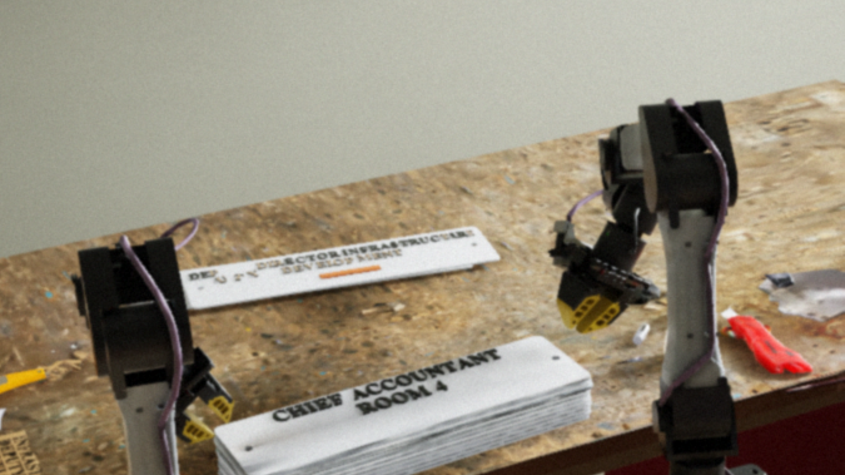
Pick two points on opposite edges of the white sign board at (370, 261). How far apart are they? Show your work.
Physical span ≈ 47.3 cm
Endpoints: (186, 291), (489, 242)
Span in the image = √((489 - 186)² + (291 - 242)²) = 307 px
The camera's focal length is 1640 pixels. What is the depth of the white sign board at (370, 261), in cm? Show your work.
Depth = focal length × physical span / span in the image = 1640 × 47.3 / 307 = 252.7 cm
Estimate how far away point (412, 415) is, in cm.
199.8
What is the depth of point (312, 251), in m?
2.538
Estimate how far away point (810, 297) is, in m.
2.350
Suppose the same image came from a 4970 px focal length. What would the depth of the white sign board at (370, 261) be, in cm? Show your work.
Depth = focal length × physical span / span in the image = 4970 × 47.3 / 307 = 765.7 cm
